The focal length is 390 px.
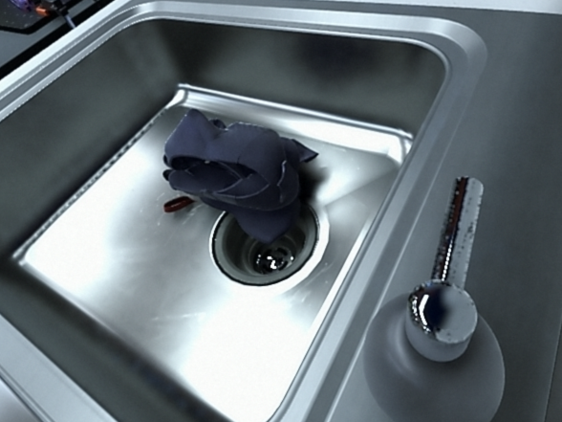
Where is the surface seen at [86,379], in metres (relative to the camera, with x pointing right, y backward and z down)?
(-0.118, -0.242, 0.100)

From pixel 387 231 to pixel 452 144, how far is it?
74 millimetres

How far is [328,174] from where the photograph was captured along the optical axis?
1.427ft

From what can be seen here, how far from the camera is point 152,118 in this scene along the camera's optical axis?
0.559m

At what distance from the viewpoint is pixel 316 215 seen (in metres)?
0.408

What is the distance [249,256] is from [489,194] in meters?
0.277

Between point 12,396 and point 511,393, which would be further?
point 12,396

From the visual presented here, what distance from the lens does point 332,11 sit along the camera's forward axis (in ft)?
1.277

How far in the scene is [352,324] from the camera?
208 millimetres

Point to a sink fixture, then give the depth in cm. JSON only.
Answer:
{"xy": [450, 322], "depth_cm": 12.8}

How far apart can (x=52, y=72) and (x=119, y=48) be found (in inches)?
3.66

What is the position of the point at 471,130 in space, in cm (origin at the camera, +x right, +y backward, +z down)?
(12.4, -25.8, -5.4)

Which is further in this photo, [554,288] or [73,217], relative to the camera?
[73,217]

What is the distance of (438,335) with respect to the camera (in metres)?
0.128

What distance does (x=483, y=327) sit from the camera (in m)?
0.155

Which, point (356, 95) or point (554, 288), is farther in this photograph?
point (356, 95)

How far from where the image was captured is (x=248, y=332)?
0.348 metres

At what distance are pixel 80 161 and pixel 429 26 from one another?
44.2cm

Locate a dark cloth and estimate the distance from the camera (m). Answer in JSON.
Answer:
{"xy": [258, 164], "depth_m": 0.348}
